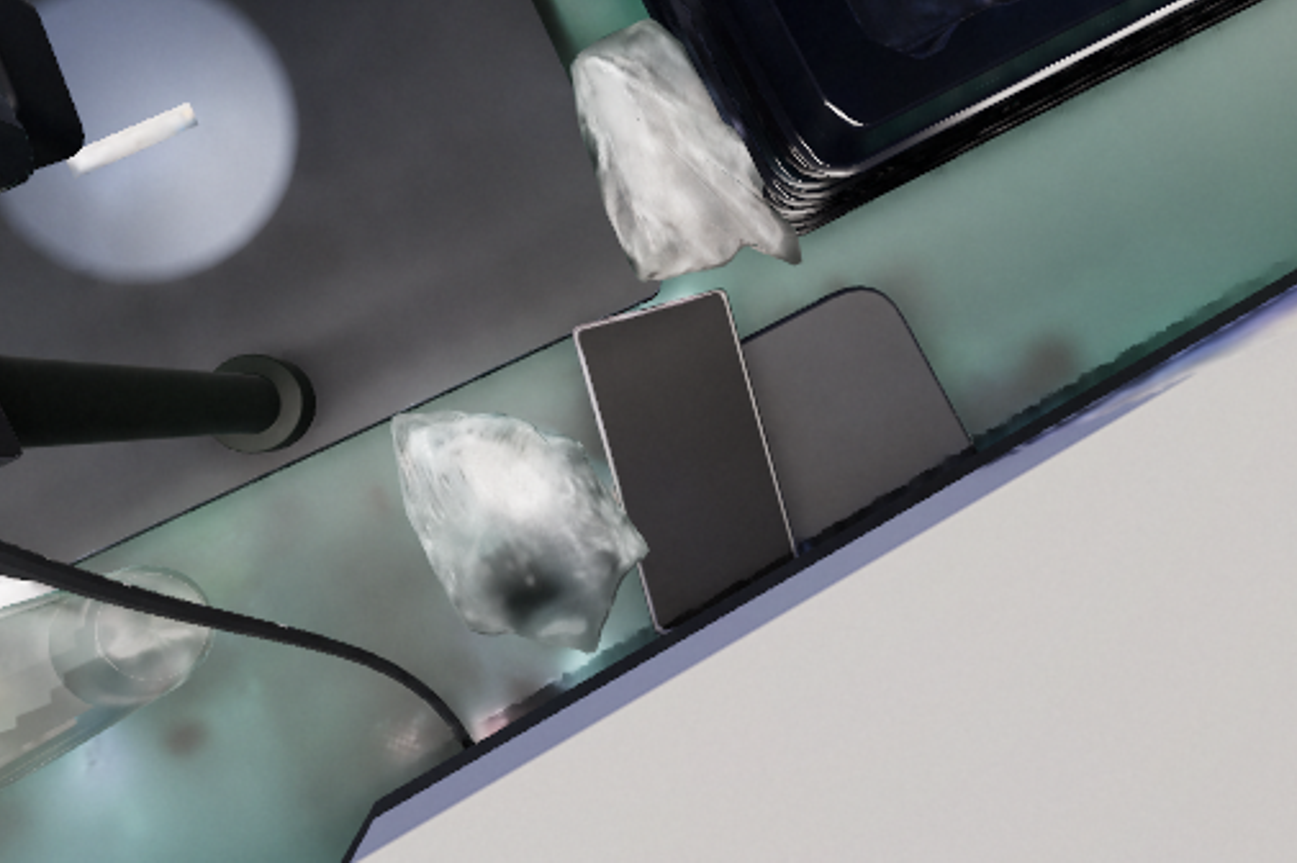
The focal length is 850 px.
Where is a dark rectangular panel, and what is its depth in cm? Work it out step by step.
Position in the image: (707, 468)
Opposite edges: (614, 482), (767, 440)
Apparent span = sqrt((767 - 614)^2 + (482 - 440)^2) = 159 px
Actual span ≈ 8.1 cm
Depth = focal length * actual span / apparent span = 850 * 8.1 / 159 = 43.3 cm
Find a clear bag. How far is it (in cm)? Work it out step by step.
Position in the image: (484, 509)
Opposite edges: (468, 413), (589, 654)
Apparent span = sqrt((589 - 468)^2 + (654 - 413)^2) = 270 px
Actual span ≈ 13.0 cm
Depth = focal length * actual span / apparent span = 850 * 13.0 / 270 = 40.9 cm
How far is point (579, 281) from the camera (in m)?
0.435
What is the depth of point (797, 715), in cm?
25.6
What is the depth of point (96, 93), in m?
0.419
